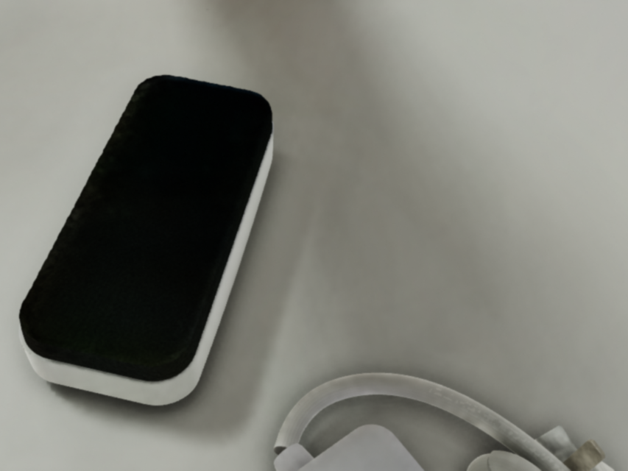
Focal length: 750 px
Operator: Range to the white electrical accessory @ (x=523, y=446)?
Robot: Roughly 9 inches from the viewpoint.
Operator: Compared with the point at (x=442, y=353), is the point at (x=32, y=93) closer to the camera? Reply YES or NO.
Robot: NO
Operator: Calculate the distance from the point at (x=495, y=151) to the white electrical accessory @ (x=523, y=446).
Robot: Somewhere around 6 inches.
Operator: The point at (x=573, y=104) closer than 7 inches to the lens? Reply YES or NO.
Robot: NO
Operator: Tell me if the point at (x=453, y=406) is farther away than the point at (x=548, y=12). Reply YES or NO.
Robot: NO
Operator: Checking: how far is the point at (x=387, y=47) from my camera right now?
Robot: About 14 inches from the camera.
